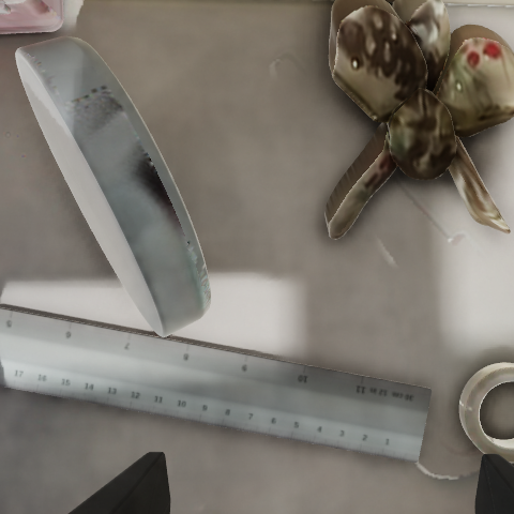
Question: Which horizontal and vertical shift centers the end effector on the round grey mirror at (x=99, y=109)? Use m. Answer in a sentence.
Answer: 0.058 metres to the left and 0.060 metres up should do it.

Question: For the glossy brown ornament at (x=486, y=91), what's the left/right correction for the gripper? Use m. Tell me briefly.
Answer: Probably 0.069 metres to the right.

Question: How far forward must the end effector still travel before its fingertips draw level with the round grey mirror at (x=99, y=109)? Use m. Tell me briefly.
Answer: Roughly 0.065 metres.

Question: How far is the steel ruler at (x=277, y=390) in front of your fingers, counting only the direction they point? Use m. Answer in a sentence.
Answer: It's 0.116 metres.

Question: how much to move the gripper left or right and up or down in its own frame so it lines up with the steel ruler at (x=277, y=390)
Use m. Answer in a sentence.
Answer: The alignment correction needed for the steel ruler at (x=277, y=390) in gripper coordinates is 0.021 metres to the left and 0.064 metres down.

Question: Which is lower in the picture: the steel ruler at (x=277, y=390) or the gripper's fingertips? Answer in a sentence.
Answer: In the picture, the gripper's fingertips appear lower than the steel ruler at (x=277, y=390).

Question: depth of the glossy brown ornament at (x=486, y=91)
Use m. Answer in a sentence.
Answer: It's roughly 0.233 metres from the lens.

